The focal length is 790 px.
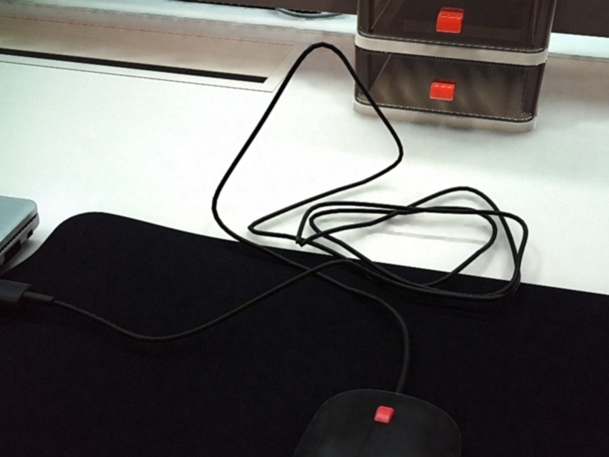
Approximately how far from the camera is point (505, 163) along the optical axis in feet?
1.687

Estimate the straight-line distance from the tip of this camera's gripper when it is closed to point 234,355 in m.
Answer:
0.251

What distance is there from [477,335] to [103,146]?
0.292 meters

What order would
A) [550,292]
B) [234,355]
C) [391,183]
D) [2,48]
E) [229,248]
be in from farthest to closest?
1. [2,48]
2. [391,183]
3. [229,248]
4. [550,292]
5. [234,355]

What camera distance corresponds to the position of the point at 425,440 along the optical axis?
0.916ft

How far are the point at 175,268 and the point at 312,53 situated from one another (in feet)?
1.109

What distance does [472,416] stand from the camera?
0.319 metres

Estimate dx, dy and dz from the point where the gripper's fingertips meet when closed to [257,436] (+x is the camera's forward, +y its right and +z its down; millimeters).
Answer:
(208, -15, 49)

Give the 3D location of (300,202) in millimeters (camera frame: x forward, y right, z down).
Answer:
(459, -2, -15)

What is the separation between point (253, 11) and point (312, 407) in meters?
0.551

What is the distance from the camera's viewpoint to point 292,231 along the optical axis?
1.454ft

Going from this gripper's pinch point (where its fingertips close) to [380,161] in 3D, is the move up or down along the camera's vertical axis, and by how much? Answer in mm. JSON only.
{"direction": "up", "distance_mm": 75}

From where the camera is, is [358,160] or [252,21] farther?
[252,21]

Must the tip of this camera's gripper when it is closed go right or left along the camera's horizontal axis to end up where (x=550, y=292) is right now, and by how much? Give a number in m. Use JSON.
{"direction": "right", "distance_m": 0.125}

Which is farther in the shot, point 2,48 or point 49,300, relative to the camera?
point 2,48

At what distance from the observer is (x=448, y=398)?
32.8 cm

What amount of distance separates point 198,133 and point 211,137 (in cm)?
1.1

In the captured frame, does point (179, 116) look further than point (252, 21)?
No

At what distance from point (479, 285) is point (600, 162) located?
0.580ft

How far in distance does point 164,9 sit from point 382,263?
48.3cm

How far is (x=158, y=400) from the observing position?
32.7cm

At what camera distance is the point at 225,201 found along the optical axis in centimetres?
47.1

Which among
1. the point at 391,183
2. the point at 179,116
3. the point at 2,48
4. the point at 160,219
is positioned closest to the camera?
the point at 160,219

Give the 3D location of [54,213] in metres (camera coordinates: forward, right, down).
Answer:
(0.459, -0.143, -0.009)

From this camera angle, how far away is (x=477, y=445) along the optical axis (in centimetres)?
30.6

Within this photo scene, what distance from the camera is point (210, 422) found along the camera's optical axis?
31.7 centimetres

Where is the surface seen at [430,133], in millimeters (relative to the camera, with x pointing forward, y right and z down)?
(553, 88, -67)
